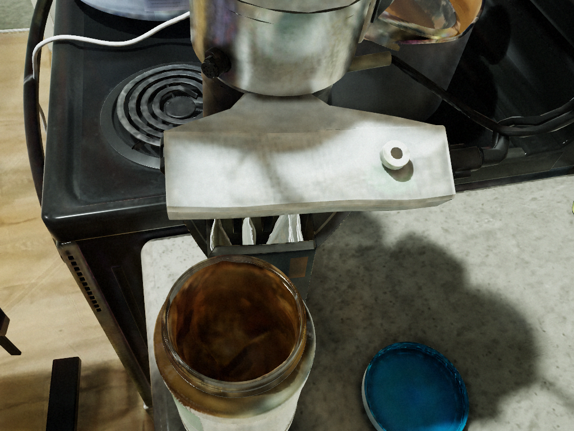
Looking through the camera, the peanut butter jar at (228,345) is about 0.380 m away.
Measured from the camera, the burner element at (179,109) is 0.573 m away.
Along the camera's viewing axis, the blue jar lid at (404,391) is 0.448 m out.
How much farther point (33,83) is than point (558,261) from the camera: 0.145 m.
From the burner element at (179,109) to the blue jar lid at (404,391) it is 0.393 m.
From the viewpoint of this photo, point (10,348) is 0.618 m away.
